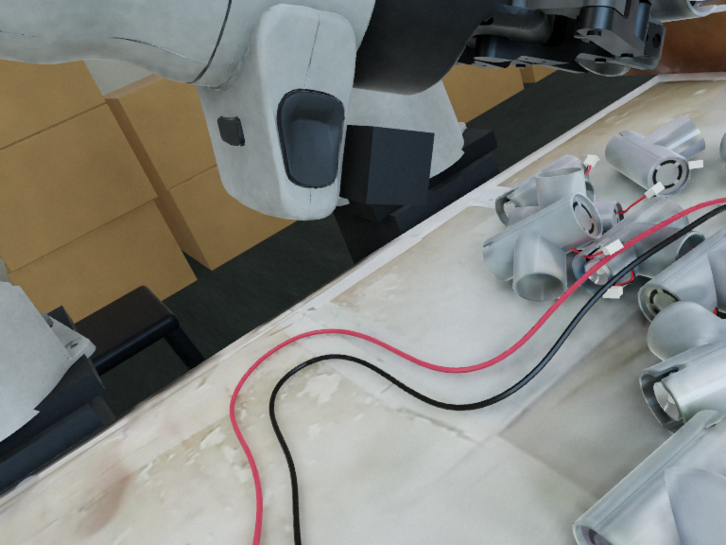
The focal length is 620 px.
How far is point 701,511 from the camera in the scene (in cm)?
21.0

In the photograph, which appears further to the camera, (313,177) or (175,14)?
(313,177)

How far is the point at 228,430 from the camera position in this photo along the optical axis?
40.0cm

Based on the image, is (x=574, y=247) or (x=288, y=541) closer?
(x=288, y=541)

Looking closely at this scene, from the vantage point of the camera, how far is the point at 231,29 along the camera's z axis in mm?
180

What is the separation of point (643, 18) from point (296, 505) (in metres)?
0.276

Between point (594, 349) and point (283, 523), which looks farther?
point (594, 349)

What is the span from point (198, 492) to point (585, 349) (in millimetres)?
238

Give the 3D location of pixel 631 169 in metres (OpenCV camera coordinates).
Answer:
(0.206, -0.078, 0.471)

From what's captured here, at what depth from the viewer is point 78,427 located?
0.492 m

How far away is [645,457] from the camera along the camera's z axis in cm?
27.5

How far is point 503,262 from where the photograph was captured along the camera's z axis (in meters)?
0.414

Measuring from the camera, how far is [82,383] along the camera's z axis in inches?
19.51

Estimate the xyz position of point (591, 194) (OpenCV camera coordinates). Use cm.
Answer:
(17.5, -6.0, 47.2)

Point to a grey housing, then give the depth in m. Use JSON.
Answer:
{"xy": [557, 231], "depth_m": 0.382}

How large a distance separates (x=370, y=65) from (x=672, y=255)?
22.6cm

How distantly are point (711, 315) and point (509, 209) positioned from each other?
21.7 centimetres

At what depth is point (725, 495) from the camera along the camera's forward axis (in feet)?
0.686
